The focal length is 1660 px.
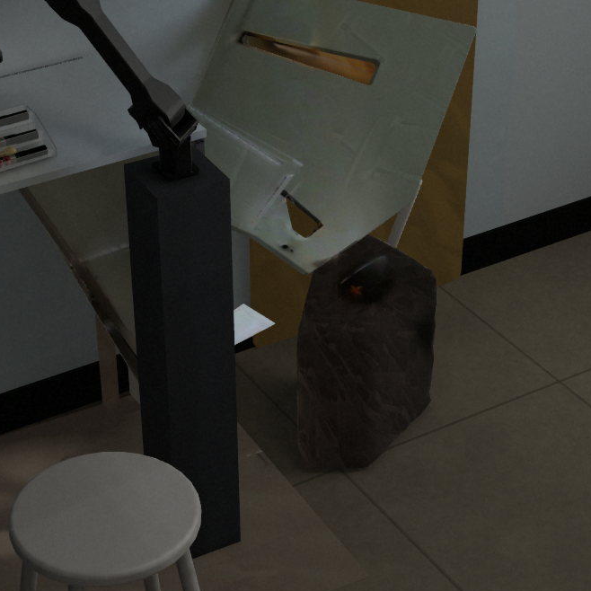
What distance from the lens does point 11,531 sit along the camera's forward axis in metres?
2.716

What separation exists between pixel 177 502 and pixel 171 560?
12.7 centimetres

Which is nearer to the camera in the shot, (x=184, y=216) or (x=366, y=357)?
(x=184, y=216)

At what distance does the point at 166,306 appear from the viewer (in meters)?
2.969

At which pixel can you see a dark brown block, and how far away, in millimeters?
(364,335), 3355 millimeters

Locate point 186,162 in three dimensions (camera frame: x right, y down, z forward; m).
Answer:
(-0.190, -0.232, 2.886)

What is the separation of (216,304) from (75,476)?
0.421 metres

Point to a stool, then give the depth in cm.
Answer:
(83, 537), 269.8 cm

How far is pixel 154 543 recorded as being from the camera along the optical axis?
2.685 metres

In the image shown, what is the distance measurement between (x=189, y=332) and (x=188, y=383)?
113 millimetres

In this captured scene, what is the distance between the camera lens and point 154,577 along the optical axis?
3.050 meters

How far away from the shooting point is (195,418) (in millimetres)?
3134

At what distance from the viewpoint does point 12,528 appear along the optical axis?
2719 millimetres

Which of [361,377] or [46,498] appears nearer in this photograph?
[46,498]

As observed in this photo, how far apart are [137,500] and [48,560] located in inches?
7.70

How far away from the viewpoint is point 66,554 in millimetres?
2664

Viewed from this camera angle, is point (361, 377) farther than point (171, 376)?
Yes

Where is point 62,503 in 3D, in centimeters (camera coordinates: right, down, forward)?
(-38.8, 34.7, 277.0)

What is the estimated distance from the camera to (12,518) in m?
2.738
